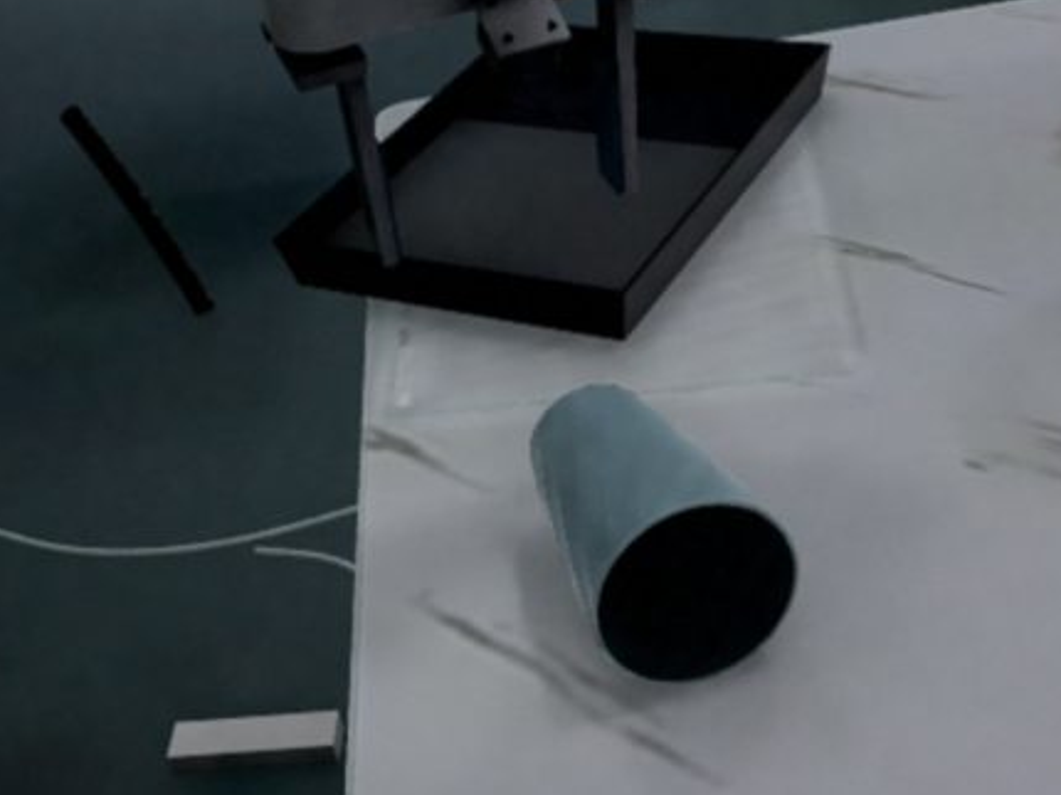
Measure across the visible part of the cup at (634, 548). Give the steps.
Real size ~ 7.7 cm
Endpoints: (579, 603), (719, 464)
Size in the image = sqrt((719 - 579)**2 + (603 - 464)**2) = 197 px
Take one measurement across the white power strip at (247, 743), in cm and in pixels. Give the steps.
Real size ~ 18.5 cm
Endpoints: (168, 749), (342, 736)
Size in the image = sqrt((342 - 168)**2 + (749 - 736)**2) = 174 px
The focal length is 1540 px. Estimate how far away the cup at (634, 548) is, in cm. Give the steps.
Depth = focal length * real size / size in the image = 1540 * 7.7 / 197 = 60.2 cm
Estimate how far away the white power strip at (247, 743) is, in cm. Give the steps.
Depth = focal length * real size / size in the image = 1540 * 18.5 / 174 = 163.7 cm
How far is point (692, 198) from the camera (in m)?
0.878
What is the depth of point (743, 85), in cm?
98.0
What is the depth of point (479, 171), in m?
0.947
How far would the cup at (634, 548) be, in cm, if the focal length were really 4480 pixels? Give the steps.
Depth = focal length * real size / size in the image = 4480 * 7.7 / 197 = 175.1 cm
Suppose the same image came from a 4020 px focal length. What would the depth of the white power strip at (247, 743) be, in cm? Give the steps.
Depth = focal length * real size / size in the image = 4020 * 18.5 / 174 = 427.4 cm
